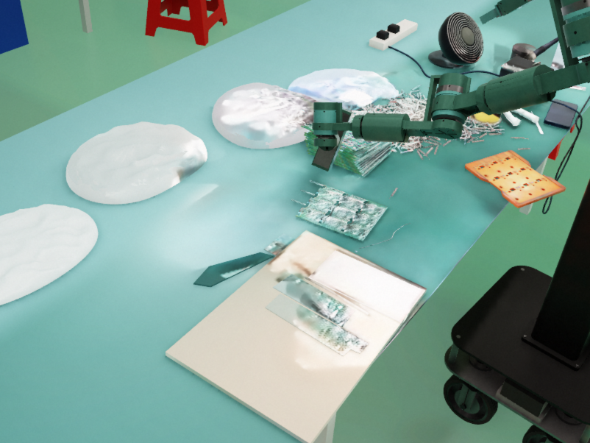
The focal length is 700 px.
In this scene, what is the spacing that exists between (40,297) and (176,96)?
35.48 inches

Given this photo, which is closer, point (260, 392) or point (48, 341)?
point (260, 392)

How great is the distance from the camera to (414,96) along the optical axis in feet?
7.403

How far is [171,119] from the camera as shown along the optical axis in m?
2.058

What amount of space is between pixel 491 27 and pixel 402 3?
0.387 metres

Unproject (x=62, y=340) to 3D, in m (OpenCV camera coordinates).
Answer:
(-0.449, 0.230, 1.374)

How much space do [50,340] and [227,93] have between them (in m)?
0.996

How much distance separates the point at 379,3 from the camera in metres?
2.894

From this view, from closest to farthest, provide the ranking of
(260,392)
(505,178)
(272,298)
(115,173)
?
(260,392) → (272,298) → (115,173) → (505,178)

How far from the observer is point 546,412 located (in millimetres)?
1885

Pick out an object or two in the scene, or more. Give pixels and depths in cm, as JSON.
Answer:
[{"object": "flat beige board", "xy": [220, 353], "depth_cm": 135.0}, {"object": "green circuit board", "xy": [327, 199], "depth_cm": 176.8}, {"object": "power strip", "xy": [388, 34], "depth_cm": 253.2}]

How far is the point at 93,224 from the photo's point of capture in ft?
5.325

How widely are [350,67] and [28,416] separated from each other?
159.3cm

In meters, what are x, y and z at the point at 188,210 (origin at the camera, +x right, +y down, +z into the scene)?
(-0.258, -0.026, 1.719)

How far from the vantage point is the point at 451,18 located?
7.916 ft

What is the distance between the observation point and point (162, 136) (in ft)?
6.111

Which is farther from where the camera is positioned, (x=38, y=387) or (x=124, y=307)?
(x=124, y=307)

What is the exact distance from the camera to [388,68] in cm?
241.3
